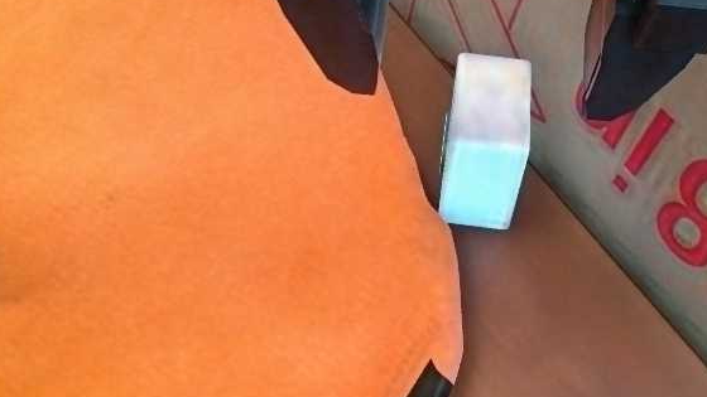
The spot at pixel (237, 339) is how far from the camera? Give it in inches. approx. 7.1 inches
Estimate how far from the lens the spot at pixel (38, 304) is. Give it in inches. approx. 7.4 inches
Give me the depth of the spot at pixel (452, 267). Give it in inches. approx. 7.2 inches
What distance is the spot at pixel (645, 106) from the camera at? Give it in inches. approx. 6.9 inches
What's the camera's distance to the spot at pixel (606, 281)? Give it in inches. approx. 7.5 inches
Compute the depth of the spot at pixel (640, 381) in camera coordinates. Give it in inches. approx. 6.8 inches
